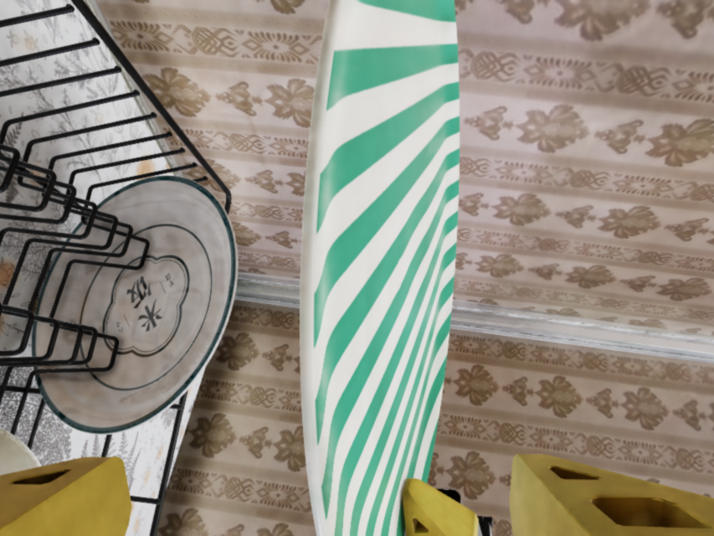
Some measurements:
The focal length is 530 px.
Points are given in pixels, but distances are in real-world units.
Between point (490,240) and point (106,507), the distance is 69.1 cm.
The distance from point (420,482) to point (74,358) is 25.7 cm.
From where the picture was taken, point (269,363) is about 89.8 cm away.
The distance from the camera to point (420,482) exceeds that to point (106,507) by 13.8 cm.
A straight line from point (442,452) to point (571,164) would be 47.7 cm long.
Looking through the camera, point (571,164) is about 58.0 cm away.
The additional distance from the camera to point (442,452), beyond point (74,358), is 45.3 cm.
